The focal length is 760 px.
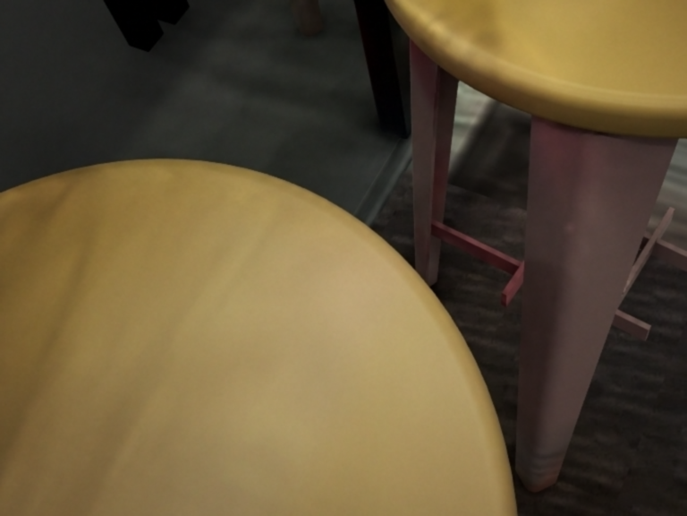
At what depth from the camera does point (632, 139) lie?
1.314ft

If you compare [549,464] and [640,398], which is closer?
[549,464]

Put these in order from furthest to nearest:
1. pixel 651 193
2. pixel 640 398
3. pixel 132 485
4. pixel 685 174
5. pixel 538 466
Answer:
pixel 685 174 → pixel 640 398 → pixel 538 466 → pixel 651 193 → pixel 132 485

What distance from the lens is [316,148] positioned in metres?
1.186

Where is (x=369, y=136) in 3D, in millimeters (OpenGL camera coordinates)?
(41, 188, -1178)

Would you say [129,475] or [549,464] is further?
[549,464]

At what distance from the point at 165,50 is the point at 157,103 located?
123 millimetres

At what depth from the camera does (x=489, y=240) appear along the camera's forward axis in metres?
1.051

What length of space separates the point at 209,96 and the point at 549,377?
84.7 cm

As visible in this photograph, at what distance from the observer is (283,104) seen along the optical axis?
124.3 centimetres

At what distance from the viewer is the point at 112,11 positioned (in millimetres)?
1300

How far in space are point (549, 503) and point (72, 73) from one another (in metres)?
1.072

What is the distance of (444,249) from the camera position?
1.057 metres

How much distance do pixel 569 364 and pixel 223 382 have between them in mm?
394

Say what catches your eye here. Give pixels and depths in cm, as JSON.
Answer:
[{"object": "stool", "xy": [522, 56], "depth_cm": 36.9}]

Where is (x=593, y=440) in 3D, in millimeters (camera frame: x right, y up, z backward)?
(295, -215, -896)

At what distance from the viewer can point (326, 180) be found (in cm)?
115.2

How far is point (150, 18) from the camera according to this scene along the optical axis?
1333mm
